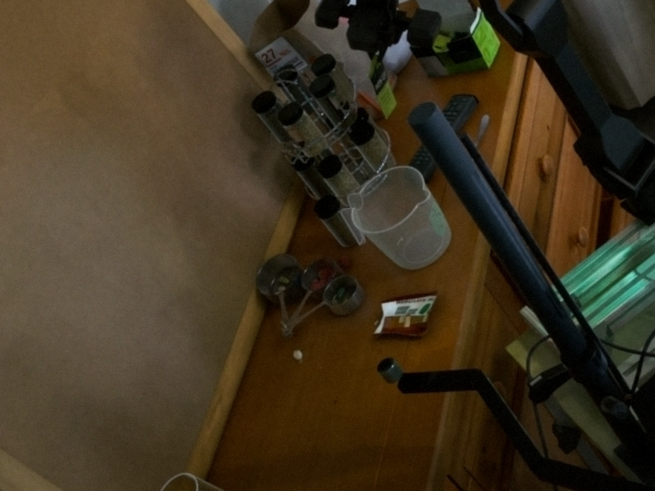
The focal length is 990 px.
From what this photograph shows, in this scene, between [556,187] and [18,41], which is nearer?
[18,41]

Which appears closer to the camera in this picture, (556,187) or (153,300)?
(153,300)

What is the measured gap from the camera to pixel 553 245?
6.313 ft

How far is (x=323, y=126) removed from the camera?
1.948 m

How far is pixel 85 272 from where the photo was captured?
140.6cm

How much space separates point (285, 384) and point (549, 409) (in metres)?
0.413

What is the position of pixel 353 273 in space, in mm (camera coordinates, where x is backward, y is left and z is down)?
(-1645, -43, 46)

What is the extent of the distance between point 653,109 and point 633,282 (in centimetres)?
153.2

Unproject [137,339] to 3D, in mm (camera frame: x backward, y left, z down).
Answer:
(-1459, 282, 140)

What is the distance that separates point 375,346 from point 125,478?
416mm

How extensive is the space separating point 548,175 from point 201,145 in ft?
2.124

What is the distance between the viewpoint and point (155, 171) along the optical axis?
1555 mm

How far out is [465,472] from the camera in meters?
1.465

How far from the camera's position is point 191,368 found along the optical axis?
5.039 ft

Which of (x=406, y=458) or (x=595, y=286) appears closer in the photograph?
(x=406, y=458)

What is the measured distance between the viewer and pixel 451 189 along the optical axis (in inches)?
64.92

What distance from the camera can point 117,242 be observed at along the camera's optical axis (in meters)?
1.464

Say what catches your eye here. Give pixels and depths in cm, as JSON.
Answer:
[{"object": "tea box", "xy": [459, 56], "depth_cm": 180.5}, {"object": "clear measuring cup", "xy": [404, 192], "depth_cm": 159.3}, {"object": "green tea packaging", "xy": [385, 104], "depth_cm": 159.3}, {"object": "spice jar", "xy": [332, 103], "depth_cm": 162.7}]
